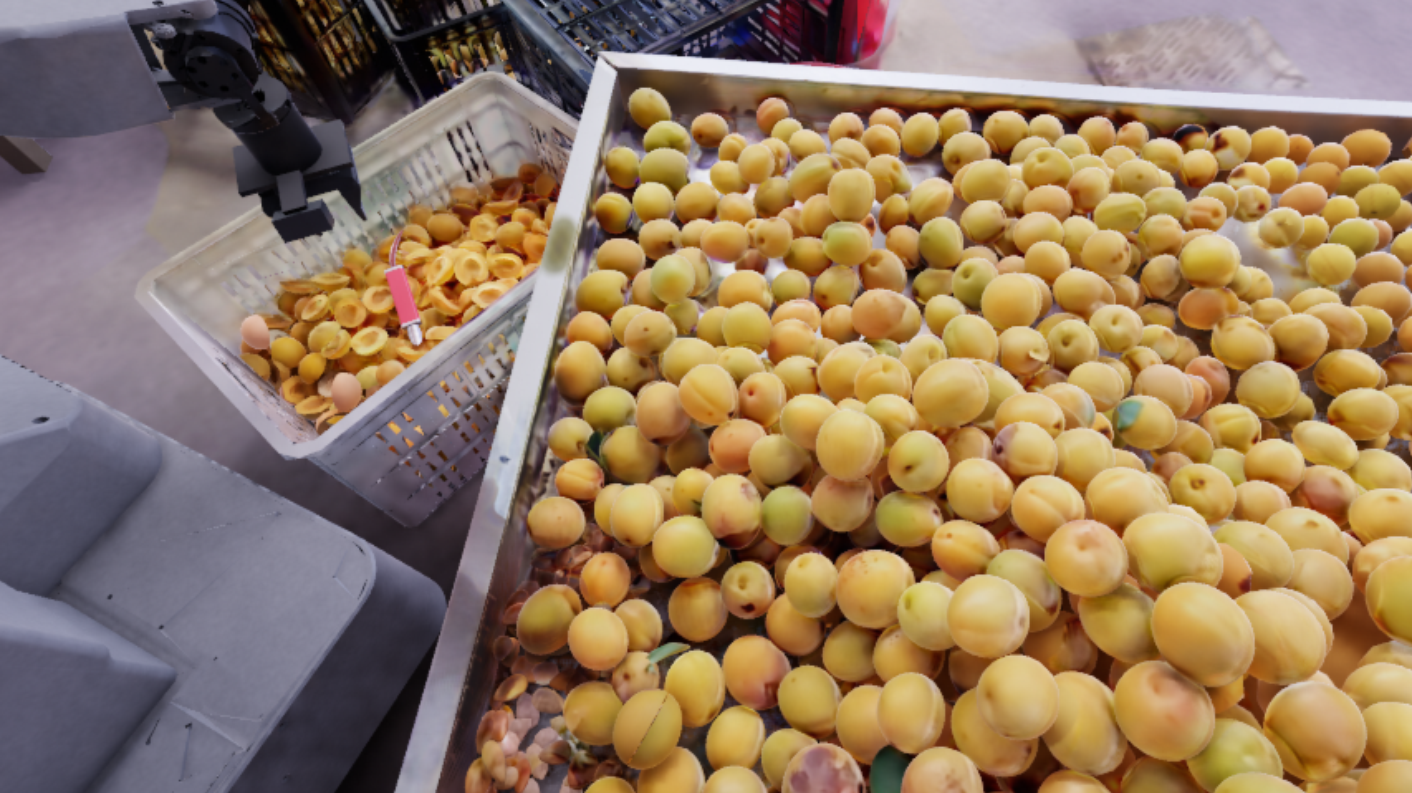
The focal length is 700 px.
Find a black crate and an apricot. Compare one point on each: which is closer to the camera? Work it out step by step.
Black crate: at (421, 65), depth ≈ 105.8 cm
Apricot: at (1328, 720), depth ≈ 32.8 cm
Comparison: 32.8 < 105.8
Answer: apricot
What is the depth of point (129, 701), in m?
0.60
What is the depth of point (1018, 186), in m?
0.68
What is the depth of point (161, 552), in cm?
69.0
